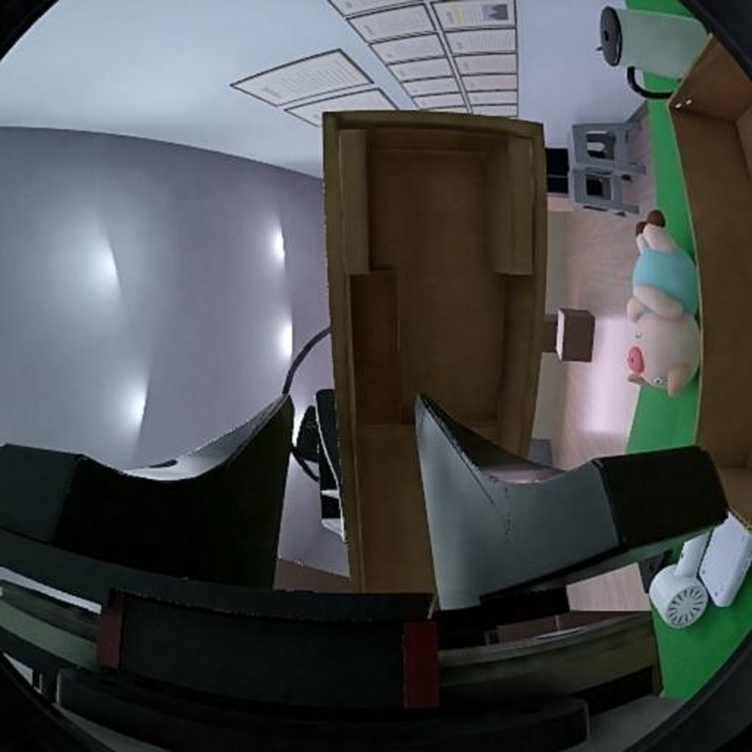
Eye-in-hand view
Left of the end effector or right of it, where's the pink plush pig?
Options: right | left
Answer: right
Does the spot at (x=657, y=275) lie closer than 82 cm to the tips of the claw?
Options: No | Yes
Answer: Yes
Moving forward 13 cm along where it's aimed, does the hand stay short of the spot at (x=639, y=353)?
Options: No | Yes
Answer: Yes
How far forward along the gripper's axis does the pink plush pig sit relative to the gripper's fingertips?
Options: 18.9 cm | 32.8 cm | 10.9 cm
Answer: 18.9 cm
